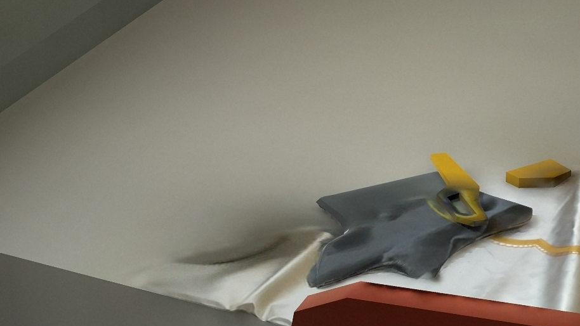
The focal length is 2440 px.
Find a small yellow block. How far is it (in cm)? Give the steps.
Position in the image: (551, 171)
Edges: (512, 184), (567, 168)
Size in the image = √((567 − 512)² + (184 − 168)²) = 57 px
True size ≈ 6.1 cm
Depth = focal length × true size / size in the image = 2440 × 6.1 / 57 = 261.1 cm
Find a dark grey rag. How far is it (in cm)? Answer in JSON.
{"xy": [385, 219], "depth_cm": 242.0}
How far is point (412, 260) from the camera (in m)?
2.365
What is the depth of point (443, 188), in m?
2.470
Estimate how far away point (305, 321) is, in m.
1.899
